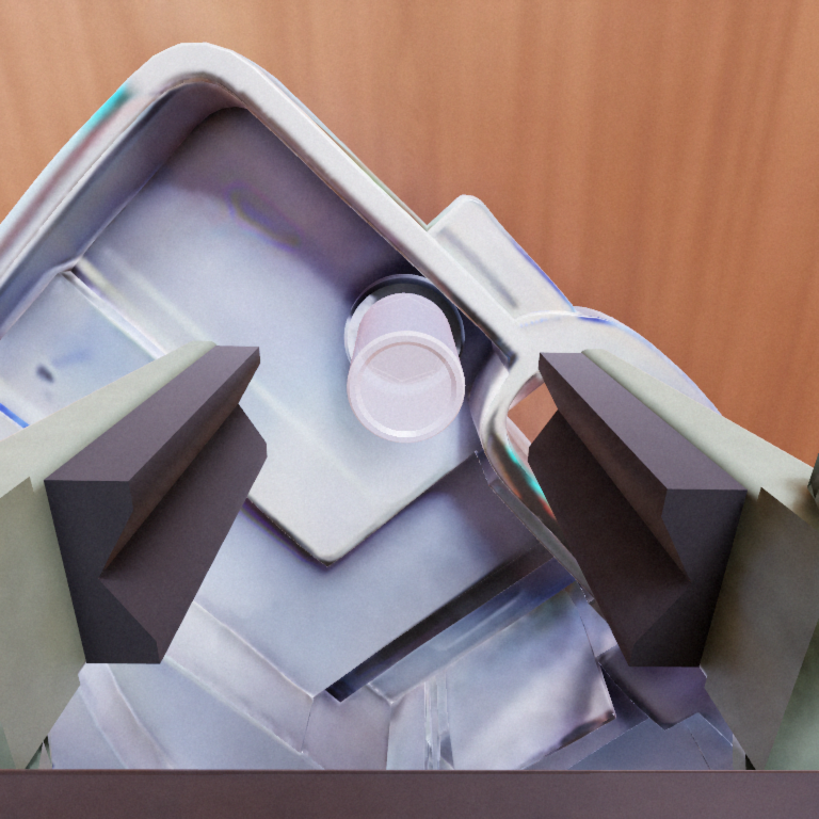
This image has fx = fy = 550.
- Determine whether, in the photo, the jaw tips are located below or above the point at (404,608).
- In the photo, the jaw tips are above the point at (404,608).
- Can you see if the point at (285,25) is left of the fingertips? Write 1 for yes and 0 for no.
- 1
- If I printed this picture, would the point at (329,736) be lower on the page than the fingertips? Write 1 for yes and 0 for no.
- 1.
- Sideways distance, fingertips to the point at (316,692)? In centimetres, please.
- Estimate: 4.0 centimetres left.
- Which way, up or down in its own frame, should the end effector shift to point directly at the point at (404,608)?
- Move the gripper down.
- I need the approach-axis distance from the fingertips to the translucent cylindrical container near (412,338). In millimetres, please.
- Roughly 17 millimetres ahead of the tips.
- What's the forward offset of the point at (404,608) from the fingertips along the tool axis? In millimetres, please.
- Something like 99 millimetres.
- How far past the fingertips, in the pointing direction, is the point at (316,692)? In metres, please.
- 0.100 metres along the approach axis.
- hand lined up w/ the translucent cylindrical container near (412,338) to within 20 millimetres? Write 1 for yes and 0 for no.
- 1
